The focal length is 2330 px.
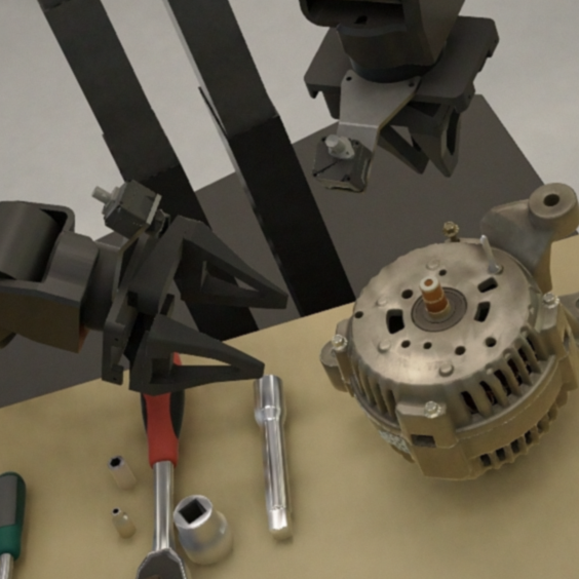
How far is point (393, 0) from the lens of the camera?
4.217ft

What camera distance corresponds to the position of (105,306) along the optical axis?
149.5 cm

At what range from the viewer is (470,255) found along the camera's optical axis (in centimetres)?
144.0

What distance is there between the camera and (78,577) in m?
1.529

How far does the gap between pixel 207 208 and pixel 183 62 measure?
1.903ft

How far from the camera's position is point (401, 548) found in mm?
1468

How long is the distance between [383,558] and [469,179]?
952mm

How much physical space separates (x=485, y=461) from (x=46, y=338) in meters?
0.299

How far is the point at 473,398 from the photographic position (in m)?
1.386

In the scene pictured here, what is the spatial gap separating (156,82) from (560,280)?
1.471 metres

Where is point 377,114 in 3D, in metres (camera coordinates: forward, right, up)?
(1.325, 0.050, 0.100)

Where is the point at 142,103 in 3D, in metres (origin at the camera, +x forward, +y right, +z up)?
(1.931, -0.122, 0.155)

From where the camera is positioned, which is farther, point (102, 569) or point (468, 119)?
point (468, 119)

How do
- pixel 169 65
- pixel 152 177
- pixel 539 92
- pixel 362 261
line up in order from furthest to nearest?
1. pixel 169 65
2. pixel 539 92
3. pixel 362 261
4. pixel 152 177

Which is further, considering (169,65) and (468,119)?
(169,65)

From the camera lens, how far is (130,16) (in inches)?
121.27

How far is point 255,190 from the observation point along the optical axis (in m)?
2.035
